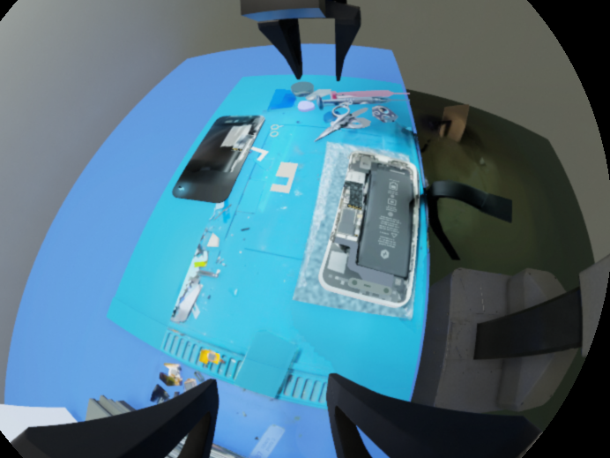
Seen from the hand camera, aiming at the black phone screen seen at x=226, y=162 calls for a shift up.
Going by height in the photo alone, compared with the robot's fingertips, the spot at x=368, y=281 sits higher.
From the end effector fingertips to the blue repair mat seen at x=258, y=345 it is 3.3 inches.
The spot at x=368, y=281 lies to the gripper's right.
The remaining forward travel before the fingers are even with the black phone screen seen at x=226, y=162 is 6.9 inches.
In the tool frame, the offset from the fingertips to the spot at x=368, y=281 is 2.7 inches right, 1.1 inches up and 2.9 inches forward.
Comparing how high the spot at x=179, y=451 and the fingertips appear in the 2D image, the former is lower.
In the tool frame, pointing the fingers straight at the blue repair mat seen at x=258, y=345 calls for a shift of 0.4 inches left and 0.9 inches down.
